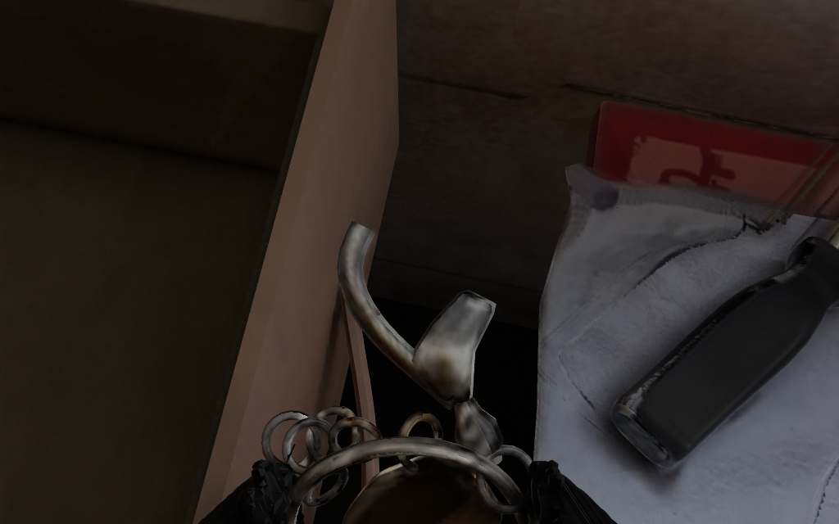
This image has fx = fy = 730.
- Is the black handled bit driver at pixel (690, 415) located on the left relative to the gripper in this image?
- no
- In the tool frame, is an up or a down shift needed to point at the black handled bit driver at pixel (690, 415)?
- down
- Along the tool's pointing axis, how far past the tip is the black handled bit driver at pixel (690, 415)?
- 13.8 centimeters
